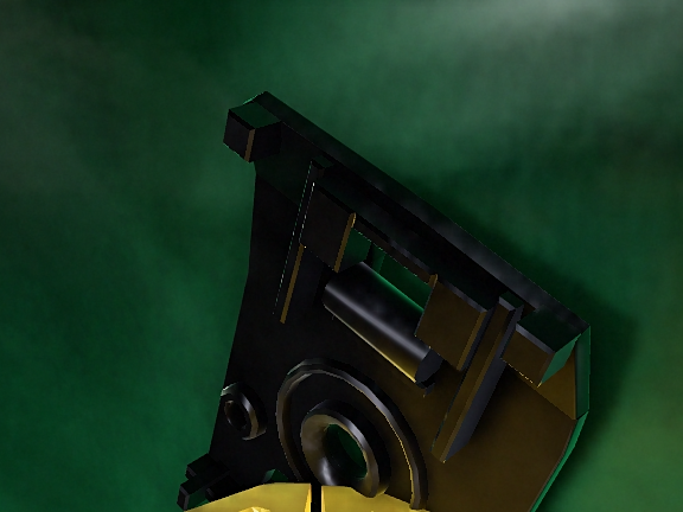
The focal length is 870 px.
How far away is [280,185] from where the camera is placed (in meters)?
0.082

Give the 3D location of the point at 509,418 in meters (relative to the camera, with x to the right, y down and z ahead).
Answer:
(0.014, 0.014, 0.072)

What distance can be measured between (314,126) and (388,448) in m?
0.032

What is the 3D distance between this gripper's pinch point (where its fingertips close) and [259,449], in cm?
1.1

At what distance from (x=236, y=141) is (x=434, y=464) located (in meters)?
0.035

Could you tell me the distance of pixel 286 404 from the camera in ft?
0.304

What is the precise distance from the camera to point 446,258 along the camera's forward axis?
0.223ft

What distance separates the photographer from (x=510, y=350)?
0.203ft

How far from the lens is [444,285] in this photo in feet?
0.216

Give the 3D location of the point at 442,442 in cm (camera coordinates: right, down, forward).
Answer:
(0.9, 1.6, 7.3)

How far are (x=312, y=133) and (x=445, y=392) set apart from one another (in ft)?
0.084

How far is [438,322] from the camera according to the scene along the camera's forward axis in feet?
0.221

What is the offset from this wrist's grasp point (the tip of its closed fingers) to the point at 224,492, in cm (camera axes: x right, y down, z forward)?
(-1.1, 0.0, 1.1)

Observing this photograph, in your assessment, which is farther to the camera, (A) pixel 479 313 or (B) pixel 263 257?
(B) pixel 263 257

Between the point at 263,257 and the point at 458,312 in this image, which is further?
the point at 263,257

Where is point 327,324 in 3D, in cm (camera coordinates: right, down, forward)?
(-0.1, 0.7, 8.4)

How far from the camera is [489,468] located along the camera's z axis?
0.076m

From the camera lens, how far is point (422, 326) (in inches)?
2.70

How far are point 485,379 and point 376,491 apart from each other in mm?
23

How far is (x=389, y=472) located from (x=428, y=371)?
0.016m

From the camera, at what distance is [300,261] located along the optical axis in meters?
0.078

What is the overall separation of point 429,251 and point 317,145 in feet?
0.046
